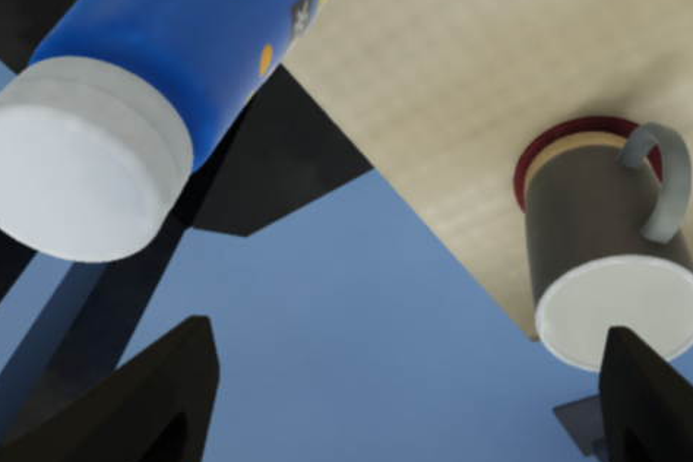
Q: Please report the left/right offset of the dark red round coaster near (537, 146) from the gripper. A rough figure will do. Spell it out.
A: Six centimetres right.
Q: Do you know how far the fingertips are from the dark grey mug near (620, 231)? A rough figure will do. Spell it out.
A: Twenty-one centimetres.
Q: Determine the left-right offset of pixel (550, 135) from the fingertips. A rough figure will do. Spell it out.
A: Seven centimetres right.
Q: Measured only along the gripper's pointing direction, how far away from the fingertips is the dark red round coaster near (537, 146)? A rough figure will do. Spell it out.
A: Twenty-five centimetres.
